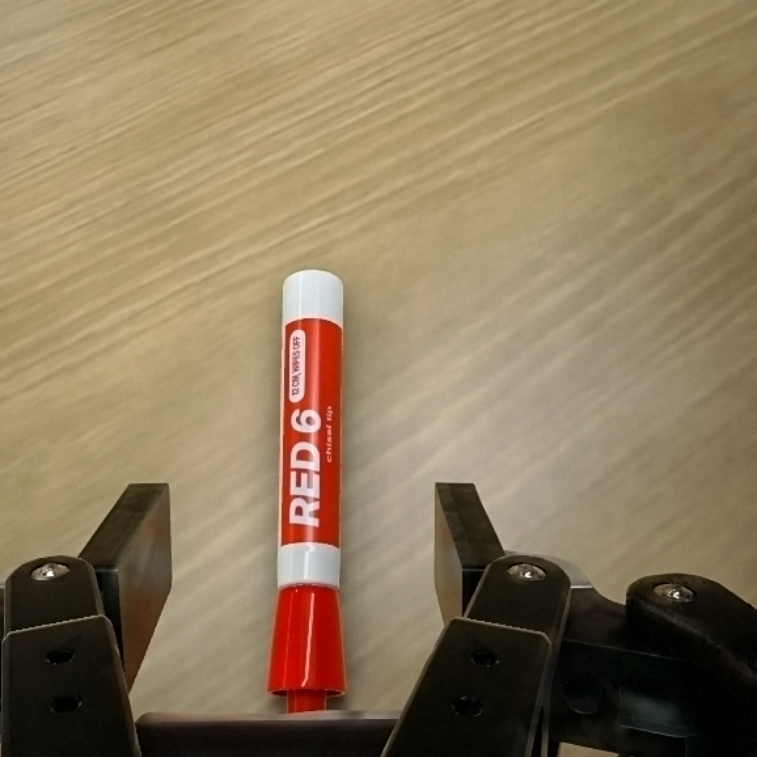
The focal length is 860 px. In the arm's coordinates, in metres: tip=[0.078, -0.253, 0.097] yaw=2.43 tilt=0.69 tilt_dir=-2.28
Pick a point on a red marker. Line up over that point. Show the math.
Red marker: pixel (312, 538)
Where the gripper would land: (310, 582)
Gap right in the image ≈ 0.000 m
Gap up in the image ≈ 0.011 m
Image right, in the arm's axes = (cos(yaw), sin(yaw)) = (cos(2.43), sin(2.43)) = (-0.757, 0.653)
Image up, in the arm's axes = (-sin(yaw), cos(yaw)) = (-0.653, -0.757)
Move = gap right * image right + gap up * image up = 0.000 * (-0.757, 0.653) + 0.011 * (-0.653, -0.757) = (-0.007, -0.008) m
Goal = tip + move = (0.078, -0.253) + (-0.007, -0.008) = (0.071, -0.261) m
Length of the move = sqrt((-0.007)^2 + (-0.008)^2) = 0.011 m
Lined up before moving (within 0.02 m)? 0.011 < 0.02, so yes
